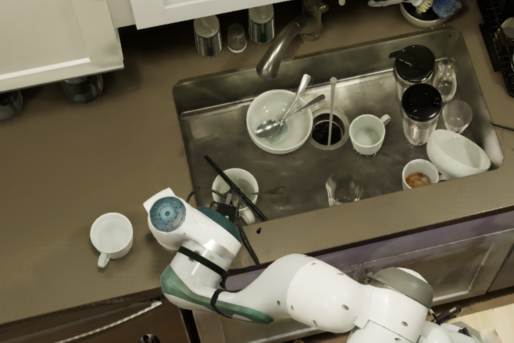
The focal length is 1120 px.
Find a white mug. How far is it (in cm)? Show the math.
Pixel: (106, 229)
Edge pixels: (106, 213), (118, 258)
Size in pixels = sqrt((118 - 106)^2 + (258 - 213)^2) = 47 px
Physical size ≈ 10.1 cm
Distance = focal length * physical size / size in pixels = 1120 * 10.1 / 47 = 240.7 cm
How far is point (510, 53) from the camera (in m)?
2.613
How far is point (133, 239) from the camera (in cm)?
249.6
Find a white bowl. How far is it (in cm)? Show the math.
Pixel: (271, 137)
Edge pixels: (246, 121), (312, 121)
Size in pixels = 312 - 246 = 66 px
Physical size ≈ 16.3 cm
Distance = focal length * physical size / size in pixels = 1120 * 16.3 / 66 = 276.6 cm
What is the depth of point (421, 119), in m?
2.643
